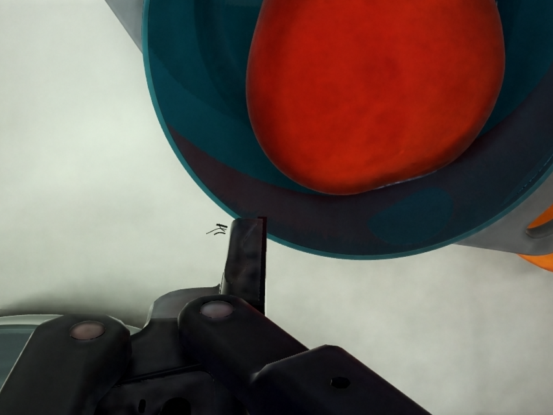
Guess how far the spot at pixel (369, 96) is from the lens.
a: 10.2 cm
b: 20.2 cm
b
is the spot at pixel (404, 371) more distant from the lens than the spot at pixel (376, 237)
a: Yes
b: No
a
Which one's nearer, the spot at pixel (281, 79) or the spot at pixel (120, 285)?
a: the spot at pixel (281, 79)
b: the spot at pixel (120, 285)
a
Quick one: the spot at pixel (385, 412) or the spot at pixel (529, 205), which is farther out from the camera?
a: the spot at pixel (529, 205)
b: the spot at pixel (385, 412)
a
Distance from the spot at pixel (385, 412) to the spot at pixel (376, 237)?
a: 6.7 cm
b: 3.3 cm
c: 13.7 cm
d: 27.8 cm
c
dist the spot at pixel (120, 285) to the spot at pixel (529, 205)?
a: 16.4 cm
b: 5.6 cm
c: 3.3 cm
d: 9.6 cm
a
